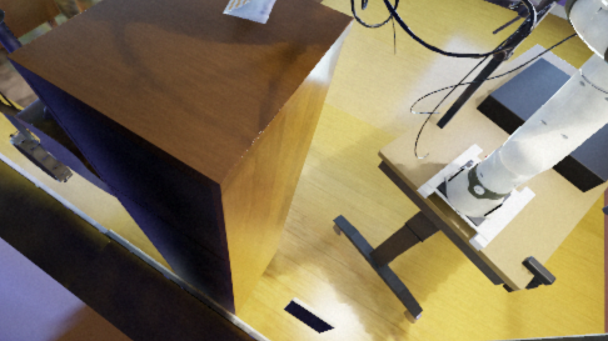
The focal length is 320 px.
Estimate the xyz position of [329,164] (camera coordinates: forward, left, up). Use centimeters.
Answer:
(219.6, -16.1, 4.8)

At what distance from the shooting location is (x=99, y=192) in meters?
1.812

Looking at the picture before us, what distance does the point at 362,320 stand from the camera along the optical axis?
1.752 meters

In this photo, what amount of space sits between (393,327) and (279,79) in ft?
5.500

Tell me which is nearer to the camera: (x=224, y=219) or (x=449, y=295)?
(x=224, y=219)

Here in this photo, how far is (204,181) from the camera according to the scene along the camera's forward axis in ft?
1.273

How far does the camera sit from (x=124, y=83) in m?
0.417

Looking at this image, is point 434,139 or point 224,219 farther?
point 434,139

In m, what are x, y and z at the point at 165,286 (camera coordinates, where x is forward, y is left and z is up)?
(1.644, 0.725, -0.601)

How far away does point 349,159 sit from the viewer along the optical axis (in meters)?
2.244

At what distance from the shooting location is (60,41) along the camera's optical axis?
43.4 cm

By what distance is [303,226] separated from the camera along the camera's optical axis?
1.944 m

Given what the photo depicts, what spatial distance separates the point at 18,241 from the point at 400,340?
2.075 metres

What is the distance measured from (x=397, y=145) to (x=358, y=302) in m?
0.958

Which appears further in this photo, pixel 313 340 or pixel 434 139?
pixel 313 340

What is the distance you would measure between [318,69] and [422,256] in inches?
68.46

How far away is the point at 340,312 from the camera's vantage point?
175.0 centimetres
